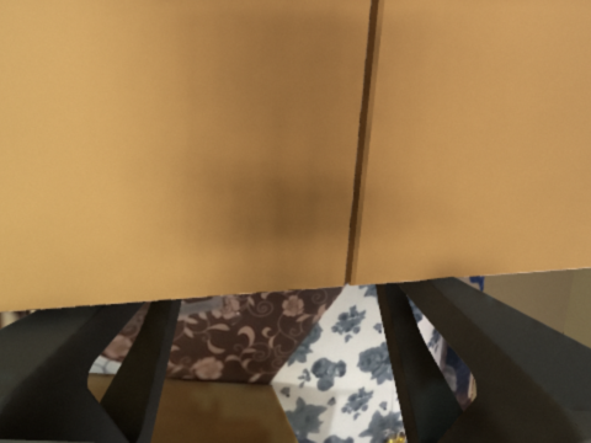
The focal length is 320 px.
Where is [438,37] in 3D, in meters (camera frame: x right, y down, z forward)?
(0.028, -0.037, 0.067)

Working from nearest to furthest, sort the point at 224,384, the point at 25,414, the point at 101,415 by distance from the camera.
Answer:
the point at 25,414 → the point at 101,415 → the point at 224,384

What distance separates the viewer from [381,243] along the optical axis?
0.07 metres

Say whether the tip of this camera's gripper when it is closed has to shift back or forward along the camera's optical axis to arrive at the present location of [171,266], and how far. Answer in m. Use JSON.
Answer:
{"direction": "back", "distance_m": 0.057}

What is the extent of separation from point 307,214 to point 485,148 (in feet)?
0.14

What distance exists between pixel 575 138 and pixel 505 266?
0.113 feet

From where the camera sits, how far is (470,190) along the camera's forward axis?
7.9cm

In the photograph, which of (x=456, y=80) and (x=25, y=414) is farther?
(x=456, y=80)

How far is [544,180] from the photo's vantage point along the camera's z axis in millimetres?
84

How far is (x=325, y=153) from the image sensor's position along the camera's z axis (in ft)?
0.22

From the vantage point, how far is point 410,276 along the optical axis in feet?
0.26

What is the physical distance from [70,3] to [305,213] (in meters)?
0.05

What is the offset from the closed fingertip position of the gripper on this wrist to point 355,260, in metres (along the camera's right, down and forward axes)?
(0.020, 0.000, -0.044)

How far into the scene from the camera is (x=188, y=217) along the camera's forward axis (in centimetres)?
6.1

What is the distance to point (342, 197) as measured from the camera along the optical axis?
0.07m

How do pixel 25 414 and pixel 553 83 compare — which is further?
pixel 553 83

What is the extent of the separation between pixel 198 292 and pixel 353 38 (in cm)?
5.8

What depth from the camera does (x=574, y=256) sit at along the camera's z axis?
9.4 centimetres

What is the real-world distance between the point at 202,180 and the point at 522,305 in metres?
1.83

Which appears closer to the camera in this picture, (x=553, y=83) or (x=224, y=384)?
(x=553, y=83)

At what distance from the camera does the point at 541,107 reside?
7.8 centimetres

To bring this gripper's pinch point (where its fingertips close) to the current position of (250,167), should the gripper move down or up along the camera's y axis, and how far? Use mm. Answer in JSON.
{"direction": "up", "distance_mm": 19}

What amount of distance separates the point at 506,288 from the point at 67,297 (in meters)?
1.73

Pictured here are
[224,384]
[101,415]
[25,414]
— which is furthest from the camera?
[224,384]

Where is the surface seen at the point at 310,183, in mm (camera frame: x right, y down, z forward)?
(3, -8, 67)

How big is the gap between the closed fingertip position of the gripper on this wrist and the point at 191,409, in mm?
211

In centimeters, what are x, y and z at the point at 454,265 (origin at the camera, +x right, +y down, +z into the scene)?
(3.9, 1.1, 8.3)
